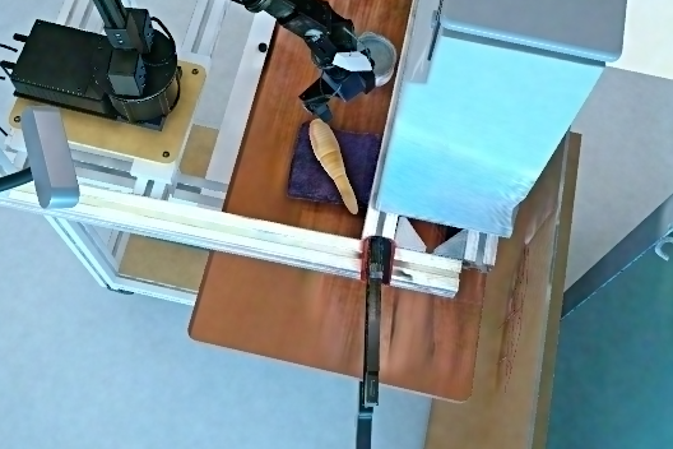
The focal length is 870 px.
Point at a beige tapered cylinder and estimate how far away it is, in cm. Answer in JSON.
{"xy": [334, 166], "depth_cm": 110.5}
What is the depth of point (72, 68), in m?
1.06
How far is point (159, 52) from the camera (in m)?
1.04
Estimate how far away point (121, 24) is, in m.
0.94
